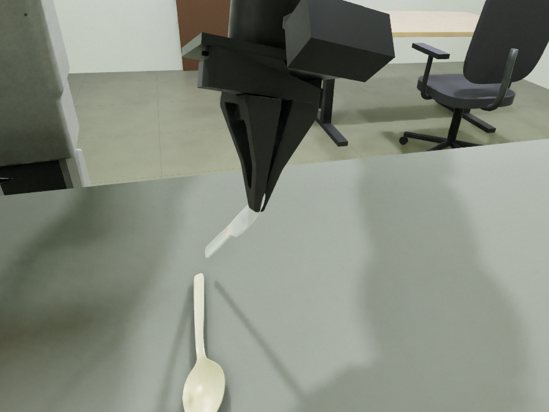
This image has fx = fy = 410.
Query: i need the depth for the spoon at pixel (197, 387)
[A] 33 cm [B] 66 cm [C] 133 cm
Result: A
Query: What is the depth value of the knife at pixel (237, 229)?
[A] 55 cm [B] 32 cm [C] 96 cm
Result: B
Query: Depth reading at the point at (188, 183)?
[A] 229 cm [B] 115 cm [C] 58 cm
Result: C
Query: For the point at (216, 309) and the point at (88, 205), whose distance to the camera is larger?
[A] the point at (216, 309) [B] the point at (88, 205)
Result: B
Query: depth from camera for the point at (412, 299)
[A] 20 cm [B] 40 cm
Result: B
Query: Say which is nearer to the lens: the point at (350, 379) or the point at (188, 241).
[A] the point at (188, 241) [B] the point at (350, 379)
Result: B
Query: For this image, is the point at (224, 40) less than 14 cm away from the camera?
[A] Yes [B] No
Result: B
